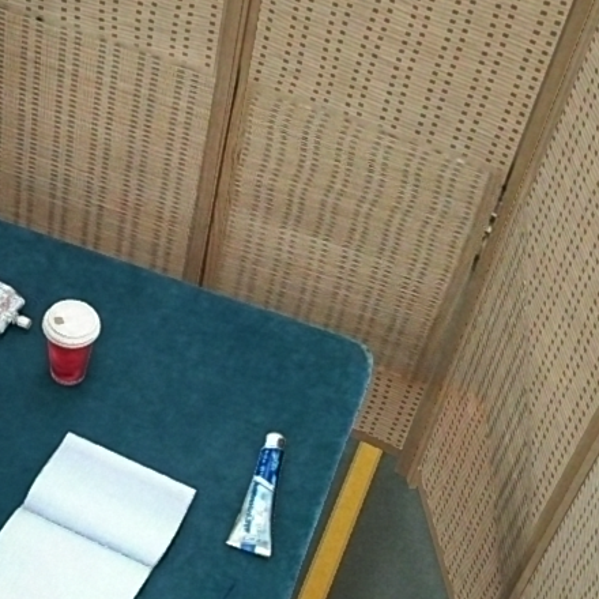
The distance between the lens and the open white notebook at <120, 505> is 2.01 metres.
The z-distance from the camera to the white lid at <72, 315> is 2.10 metres.
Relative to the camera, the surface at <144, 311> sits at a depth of 2.29 metres.
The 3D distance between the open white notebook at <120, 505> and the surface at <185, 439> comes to 0.17 metres.
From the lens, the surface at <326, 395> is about 2.23 metres away.
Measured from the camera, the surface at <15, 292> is 2.24 metres away.
